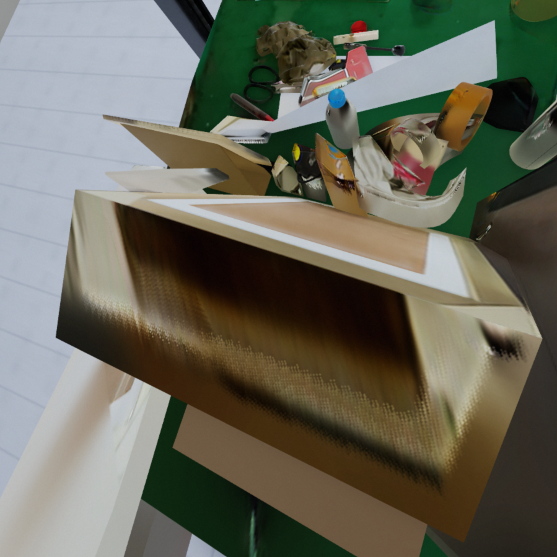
**Note to self: check how much farther the scissors at (293,87) is from the camera than point (321,451).**
373 millimetres

**Note to self: check how much farther the large white paper sheet at (446,62) is from the camera than point (368,450).**
206 millimetres

**Note to self: check how much farther the brown rag at (287,39) is from the camera than point (279,341).**
367 millimetres

**Note to self: check how much farther point (493,46) is from the camera than point (181,238).**
162 millimetres

**Where along the depth axis is point (346,362), counting from the camera?**
195 millimetres

**Please report the distance between the lens and point (280,259).**
197 millimetres

